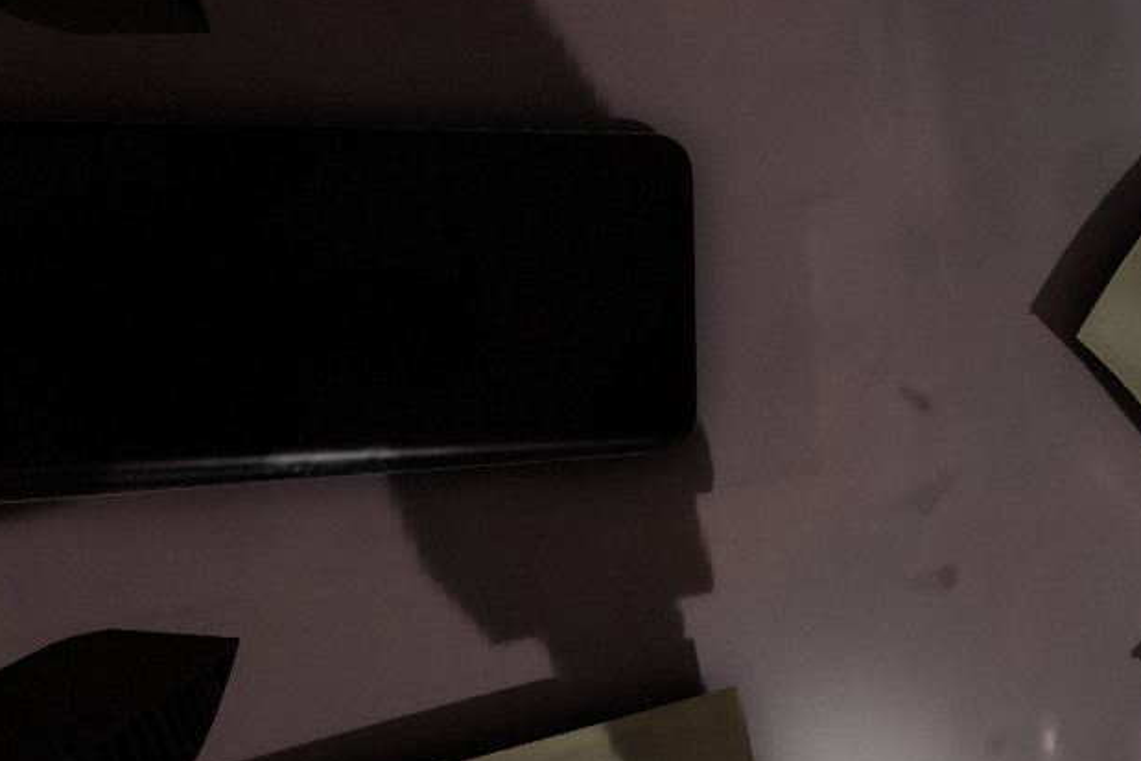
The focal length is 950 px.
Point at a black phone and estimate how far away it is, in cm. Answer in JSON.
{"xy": [220, 343], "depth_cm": 21.2}
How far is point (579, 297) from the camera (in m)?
0.228
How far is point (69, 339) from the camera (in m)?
0.205
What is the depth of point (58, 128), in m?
0.199
